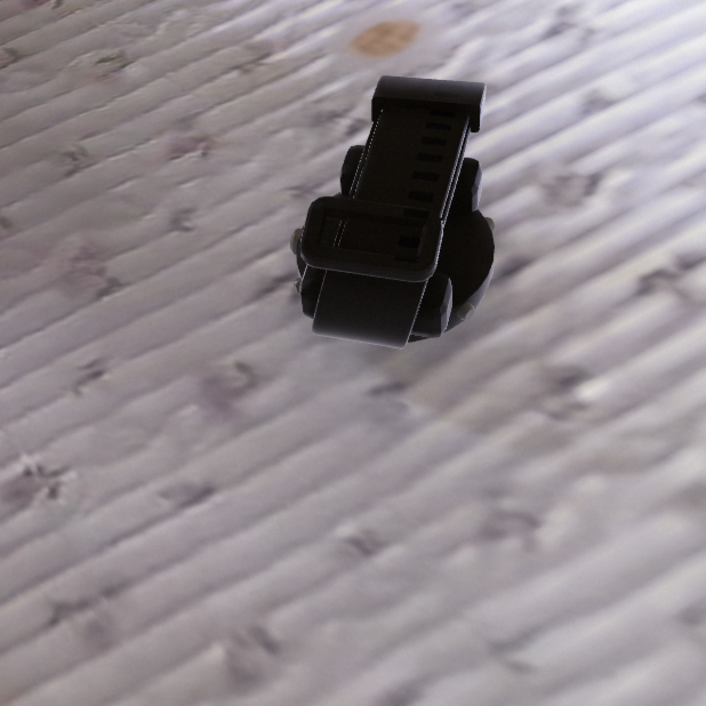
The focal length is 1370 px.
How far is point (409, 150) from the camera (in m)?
0.309
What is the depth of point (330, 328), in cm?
32.4
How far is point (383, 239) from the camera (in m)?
0.302
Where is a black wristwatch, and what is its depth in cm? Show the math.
Position in the image: (372, 243)
Edges: (385, 345), (405, 76)
Span in pixels = √((405 − 385)² + (345 − 76)²) = 270 px
True span ≈ 6.3 cm
Depth = focal length × true span ÷ span in pixels = 1370 × 6.3 ÷ 270 = 32.0 cm
